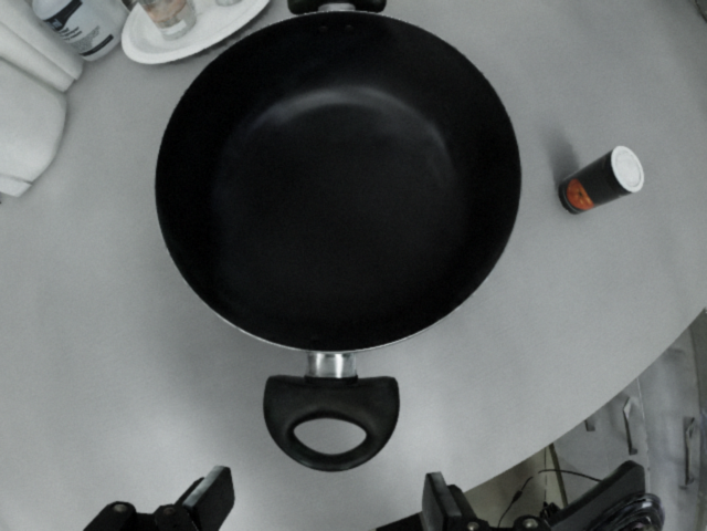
Operator: Would a 1.7 inches advance of the TCP along its approach vector fall short of the small spice jar at (588, 196)?
Robot: yes
Operator: What vertical correction in the tool frame aligns the tool tip with the black pot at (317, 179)?
Robot: 8 inches up
Operator: Move the jaws to point at the small spice jar at (588, 196): how far each way?
Robot: 9 inches to the right, 7 inches up
Operator: How far ahead of the fingertips is the black pot, measured along the gripper's pointing direction?
Robot: 6 inches
Operator: Before grasping the black pot, does the gripper need to go left?
Robot: yes
Operator: Give the horizontal offset in the image from the fingertips to the spot at pixel (102, 340).
Robot: 10 inches to the left
